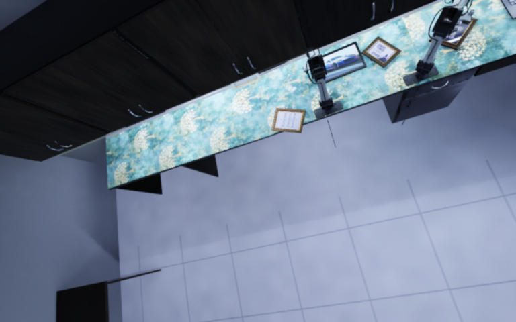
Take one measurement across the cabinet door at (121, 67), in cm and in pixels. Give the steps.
Real size ~ 60.7 cm
Endpoints: (81, 47), (186, 101)
Size in the image = sqrt((186 - 81)**2 + (101 - 47)**2) = 118 px
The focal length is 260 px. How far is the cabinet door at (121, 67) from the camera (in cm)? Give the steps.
Distance = focal length * real size / size in the image = 260 * 60.7 / 118 = 133.7 cm
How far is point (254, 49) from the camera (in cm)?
134.2
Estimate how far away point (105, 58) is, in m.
1.20
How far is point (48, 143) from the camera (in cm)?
179.5
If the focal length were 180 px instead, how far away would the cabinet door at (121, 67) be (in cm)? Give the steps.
Distance = focal length * real size / size in the image = 180 * 60.7 / 118 = 92.6 cm
